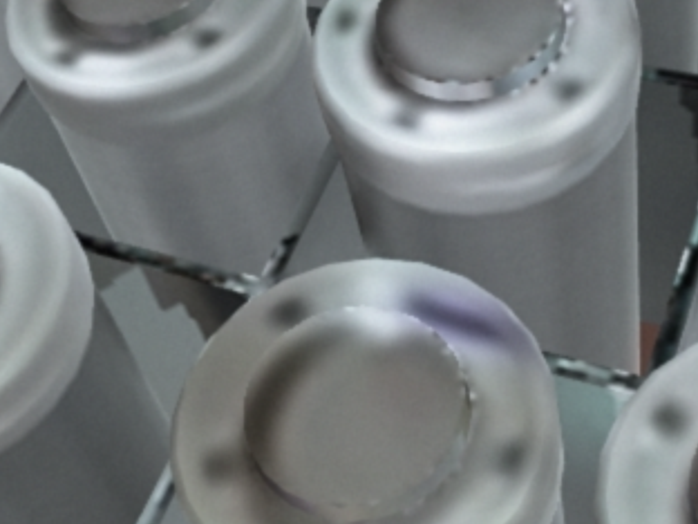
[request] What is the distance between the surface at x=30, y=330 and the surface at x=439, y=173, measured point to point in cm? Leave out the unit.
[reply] 4.2
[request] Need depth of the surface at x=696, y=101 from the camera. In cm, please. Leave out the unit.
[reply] 17.2
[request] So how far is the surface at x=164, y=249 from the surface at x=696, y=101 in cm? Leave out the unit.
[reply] 6.6
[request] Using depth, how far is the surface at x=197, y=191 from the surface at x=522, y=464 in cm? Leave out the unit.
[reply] 6.1
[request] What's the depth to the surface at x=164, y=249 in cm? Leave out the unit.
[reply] 17.5
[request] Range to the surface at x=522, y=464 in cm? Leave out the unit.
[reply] 11.9
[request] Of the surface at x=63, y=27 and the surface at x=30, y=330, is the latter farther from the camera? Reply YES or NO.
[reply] NO
